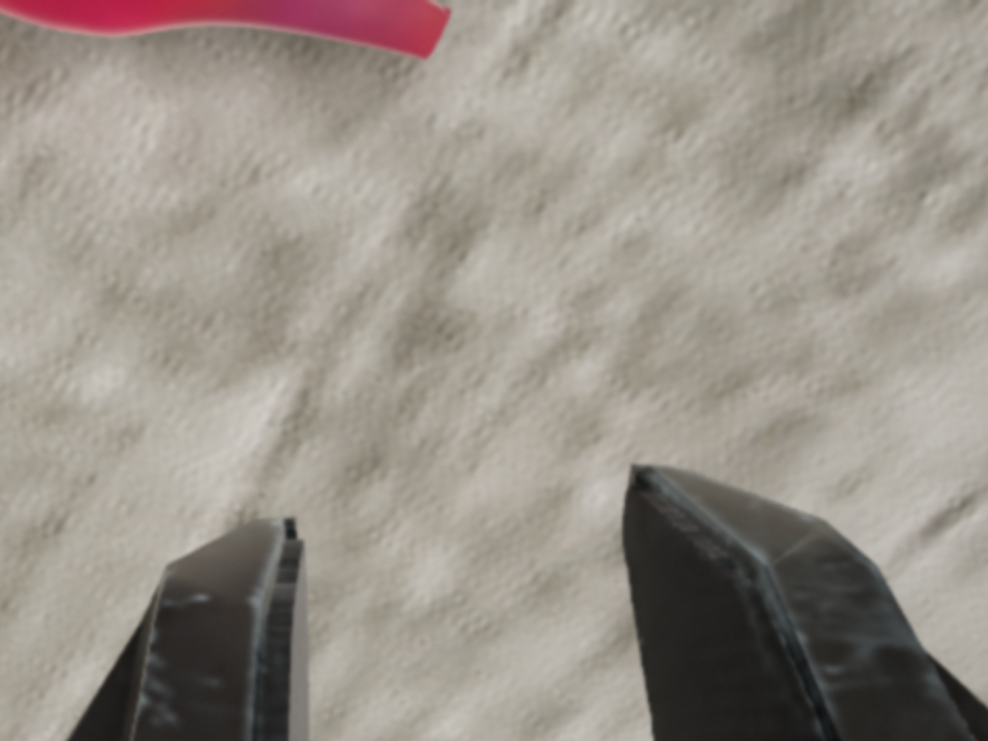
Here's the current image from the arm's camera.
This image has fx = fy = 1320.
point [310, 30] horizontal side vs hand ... Left.
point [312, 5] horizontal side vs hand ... Left.
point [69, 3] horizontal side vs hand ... Left.
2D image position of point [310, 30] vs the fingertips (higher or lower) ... Higher.
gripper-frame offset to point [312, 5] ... Left 0.012 meters, up 0.032 meters, forward 0.041 meters.
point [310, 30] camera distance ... 0.128 meters.
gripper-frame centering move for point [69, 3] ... Left 0.035 meters, up 0.033 meters.
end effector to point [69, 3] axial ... 0.038 meters.
